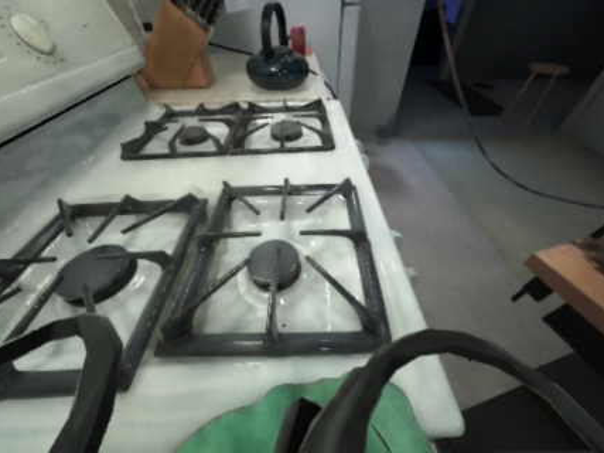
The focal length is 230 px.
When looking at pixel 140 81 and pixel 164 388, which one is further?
pixel 140 81

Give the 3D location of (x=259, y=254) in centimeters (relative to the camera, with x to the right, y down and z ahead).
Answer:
(-5.3, 3.6, 30.3)

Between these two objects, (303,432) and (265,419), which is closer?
(303,432)

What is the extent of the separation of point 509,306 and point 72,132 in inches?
70.65

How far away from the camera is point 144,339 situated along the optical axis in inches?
9.24

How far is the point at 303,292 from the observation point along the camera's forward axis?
28.7cm

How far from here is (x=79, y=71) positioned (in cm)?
43.9

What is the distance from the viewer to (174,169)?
1.531ft

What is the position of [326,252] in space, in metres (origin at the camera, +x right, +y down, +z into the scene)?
(0.037, 0.037, 0.328)

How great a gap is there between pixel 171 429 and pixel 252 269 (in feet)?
0.499

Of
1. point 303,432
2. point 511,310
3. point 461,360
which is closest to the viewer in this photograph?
point 303,432

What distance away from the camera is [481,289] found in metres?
1.227

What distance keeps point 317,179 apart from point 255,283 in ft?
0.728

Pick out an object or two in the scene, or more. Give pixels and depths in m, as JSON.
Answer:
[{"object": "stove grate", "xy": [251, 346], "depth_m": 0.221}, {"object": "knife block", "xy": [164, 54], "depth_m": 0.702}, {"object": "black kettle", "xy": [290, 68], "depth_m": 0.691}]

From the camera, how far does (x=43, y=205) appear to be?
39.9 cm

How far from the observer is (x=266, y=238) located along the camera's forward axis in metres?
0.355

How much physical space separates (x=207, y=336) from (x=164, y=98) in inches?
29.66

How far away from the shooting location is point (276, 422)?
0.167m
